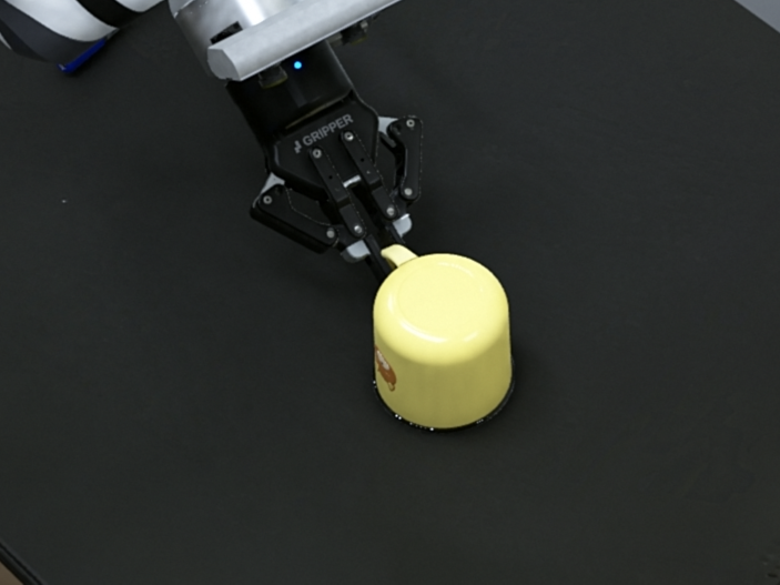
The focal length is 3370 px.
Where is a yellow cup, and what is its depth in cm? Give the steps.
Pixel: (442, 321)
Opposite edges: (441, 432), (447, 254)
Span in the image = sqrt((447 - 441)^2 + (432 - 254)^2) = 178 px
Physical span ≈ 11.8 cm
Depth = focal length * physical span / span in the image = 3370 * 11.8 / 178 = 223.4 cm
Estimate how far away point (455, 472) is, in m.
2.203
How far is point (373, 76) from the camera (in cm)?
243.8
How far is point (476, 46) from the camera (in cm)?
245.7
